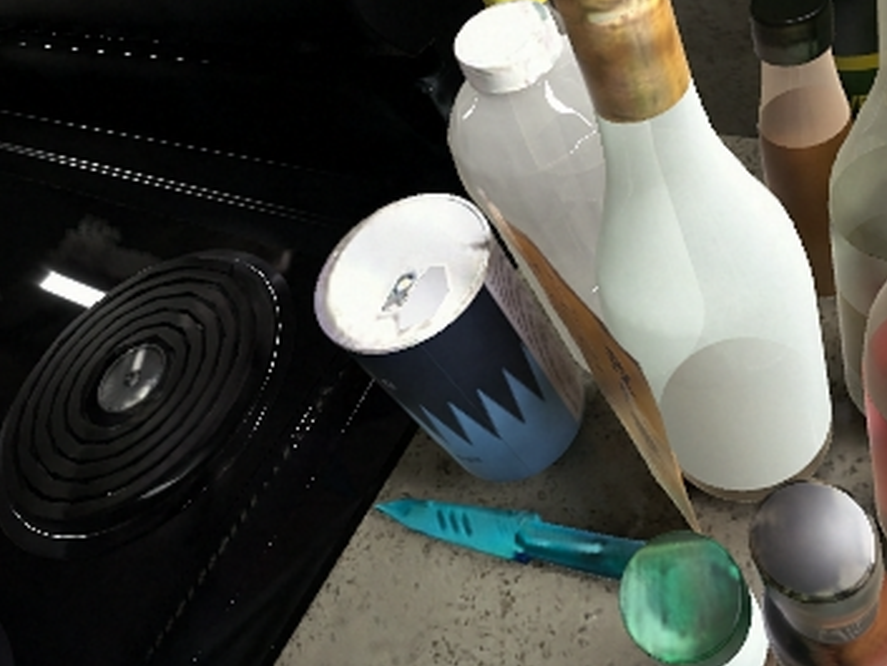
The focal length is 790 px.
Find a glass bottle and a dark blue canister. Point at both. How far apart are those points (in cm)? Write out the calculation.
Glass bottle: at (677, 280), depth ≈ 26.0 cm
Dark blue canister: at (456, 317), depth ≈ 32.6 cm
Offset in the image plane ≈ 8.2 cm
Depth offset = 32.6 − 26.0 = 6.6 cm
Total distance = √(offset in the image plane² + depth offset²) = √(8.2² + 6.6²) = 10.5 cm
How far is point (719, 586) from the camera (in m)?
0.250
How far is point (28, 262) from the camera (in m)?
0.637
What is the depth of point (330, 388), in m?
0.437
